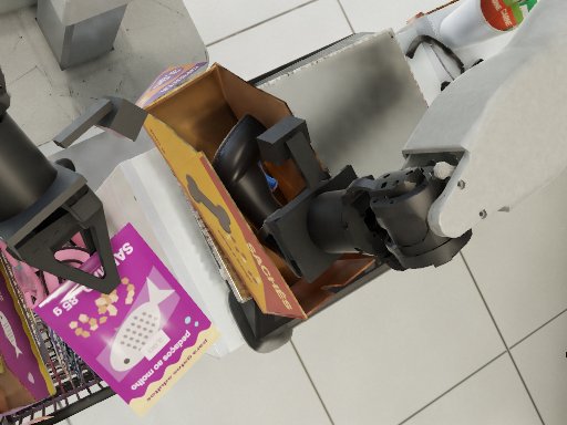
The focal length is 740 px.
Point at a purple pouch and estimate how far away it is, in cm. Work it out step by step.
Location: (132, 359)
Edge pixels: (87, 364), (174, 276)
Size in pixels = √((174 - 87)² + (364 - 276)²) = 124 px
Physical size ≈ 9.6 cm
Depth = focal length × physical size / size in pixels = 740 × 9.6 / 124 = 57.3 cm
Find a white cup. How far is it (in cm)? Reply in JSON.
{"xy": [465, 35], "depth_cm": 106.8}
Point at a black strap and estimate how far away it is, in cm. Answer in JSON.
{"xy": [437, 45], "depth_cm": 111.3}
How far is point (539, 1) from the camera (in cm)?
63.6
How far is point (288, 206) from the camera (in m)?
0.690
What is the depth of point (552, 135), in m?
0.577
